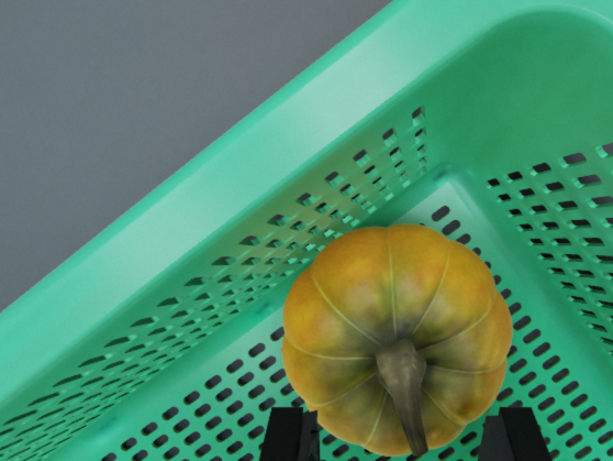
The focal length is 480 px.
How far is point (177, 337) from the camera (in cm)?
15.5
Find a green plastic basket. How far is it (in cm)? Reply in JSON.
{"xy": [93, 341], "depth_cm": 10.2}
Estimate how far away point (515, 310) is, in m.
0.20
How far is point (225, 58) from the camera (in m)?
0.19
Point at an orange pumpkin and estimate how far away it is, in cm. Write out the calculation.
Pixel: (407, 294)
Opposite edges: (320, 251), (472, 422)
Size in the image = sqrt((472 - 320)^2 + (422 - 251)^2) = 229 px
Real size: about 7.3 cm
Depth = focal length * real size / size in the image = 480 * 7.3 / 229 = 15.3 cm
